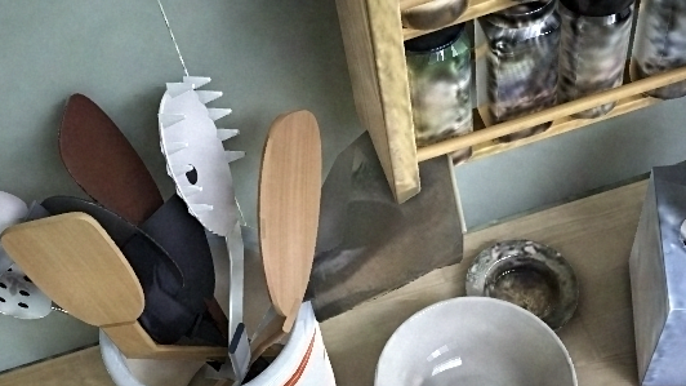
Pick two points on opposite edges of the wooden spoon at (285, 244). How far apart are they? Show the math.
Real span ≈ 13.5 cm
Opposite edges: (280, 337), (294, 109)
Apparent span = sqrt((294 - 280)^2 + (337 - 109)^2) = 228 px
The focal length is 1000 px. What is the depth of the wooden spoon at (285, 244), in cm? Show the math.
Depth = focal length * real span / apparent span = 1000 * 13.5 / 228 = 59.2 cm
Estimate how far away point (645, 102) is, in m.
0.635
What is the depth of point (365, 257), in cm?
61.3
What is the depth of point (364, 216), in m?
0.624
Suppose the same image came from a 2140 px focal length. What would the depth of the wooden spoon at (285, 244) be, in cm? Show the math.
Depth = focal length * real span / apparent span = 2140 * 13.5 / 228 = 126.7 cm
